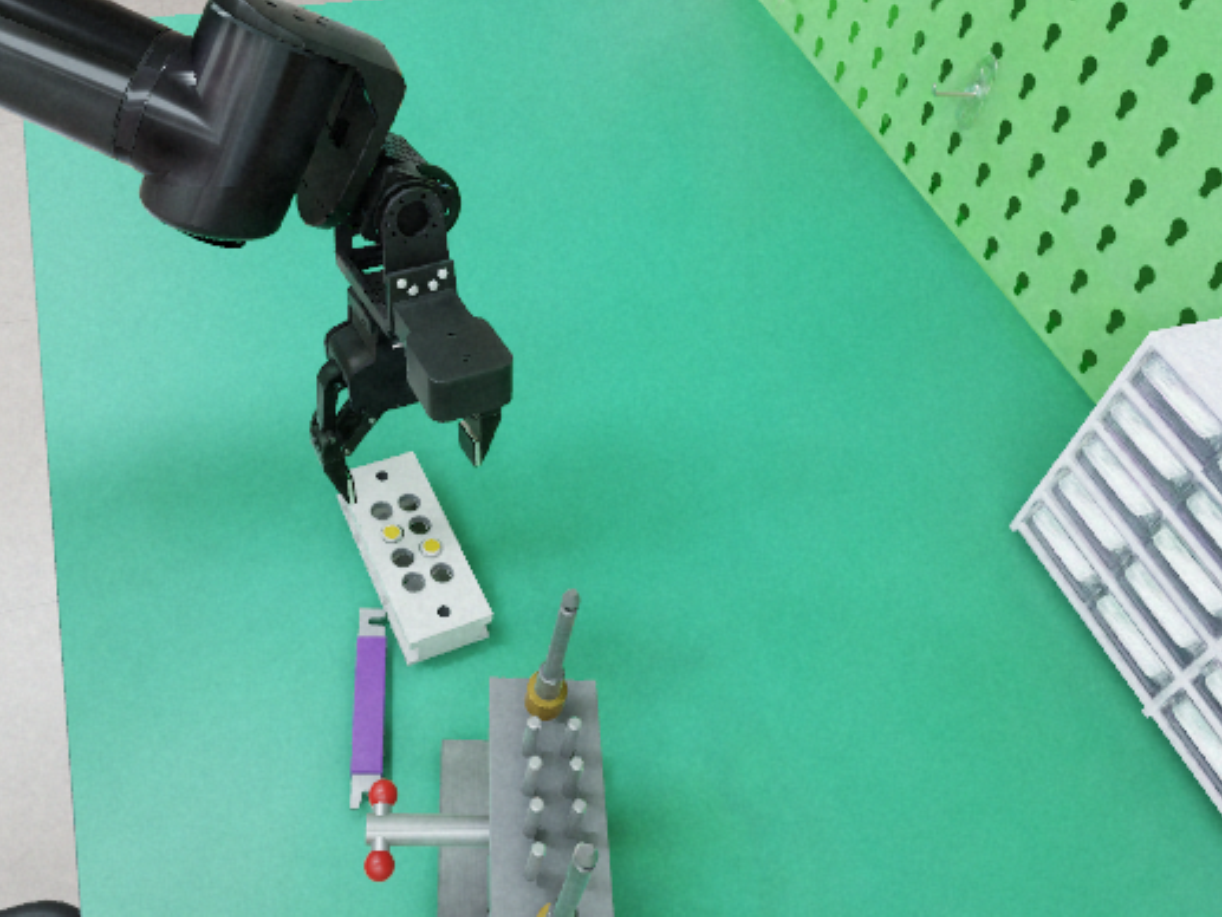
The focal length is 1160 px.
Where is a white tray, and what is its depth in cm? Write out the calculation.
Location: (405, 497)
Edges: (374, 463), (454, 649)
Size in pixels = √((454 − 374)² + (649 − 463)²) = 202 px
True size ≈ 15.1 cm
Depth = focal length × true size / size in pixels = 1160 × 15.1 / 202 = 86.7 cm
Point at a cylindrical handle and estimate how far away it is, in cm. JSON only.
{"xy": [421, 826], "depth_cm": 60.7}
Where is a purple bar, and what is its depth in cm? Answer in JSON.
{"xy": [372, 731], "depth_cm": 73.8}
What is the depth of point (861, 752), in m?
0.775
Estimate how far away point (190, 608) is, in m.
0.798
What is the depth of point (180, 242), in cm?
104.4
